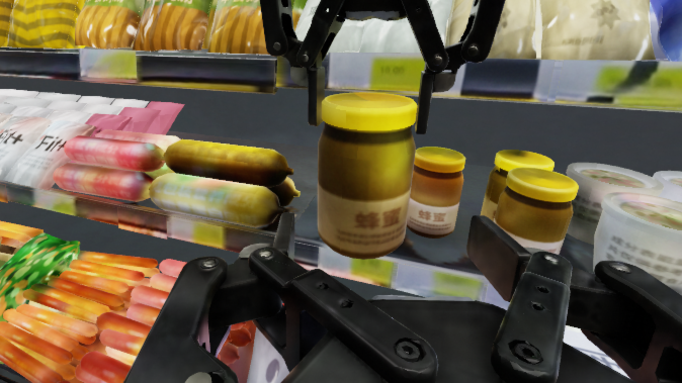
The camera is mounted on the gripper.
Operator: If you want to line up with the honey jar at (347, 151), is it a left or a right move?
Robot: Relative to my fingers, the honey jar at (347, 151) is on my left.
Operator: Along the tool's pointing axis, how far past the tip is the honey jar at (347, 151)? I need it in meters.
Robot: The remaining forward travel before the fingers are even with the honey jar at (347, 151) is 0.039 m.
Operator: Pick whichever of the spot at pixel (180, 158) and the spot at pixel (647, 225) is closer to the fingertips.
Robot: Out of the spot at pixel (180, 158) and the spot at pixel (647, 225), the TCP is closer to the spot at pixel (647, 225).
Operator: How would you describe where the spot at pixel (504, 54) is, relative to the fingers, on all three gripper axes? I need it in meters.
Robot: The TCP reaches the spot at pixel (504, 54) after a tool-frame translation of 0.138 m right, 0.094 m up and 0.151 m forward.
